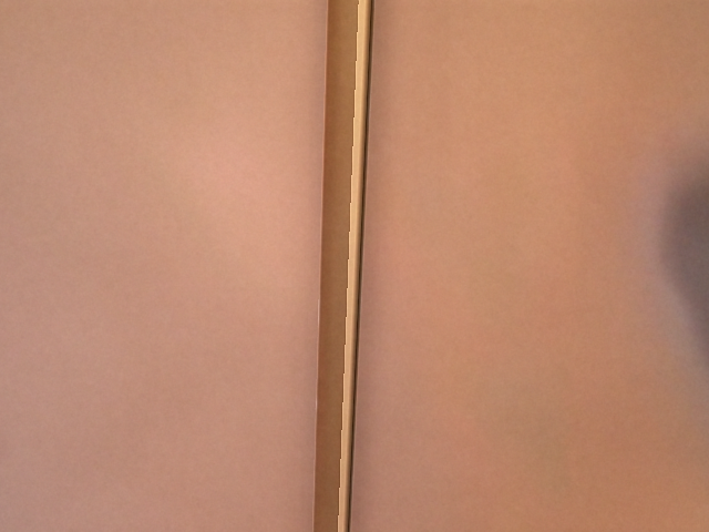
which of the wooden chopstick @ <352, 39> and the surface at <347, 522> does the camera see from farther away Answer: surface at <347, 522>
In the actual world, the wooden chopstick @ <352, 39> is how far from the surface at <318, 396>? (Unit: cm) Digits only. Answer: 5
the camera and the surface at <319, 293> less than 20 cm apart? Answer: yep
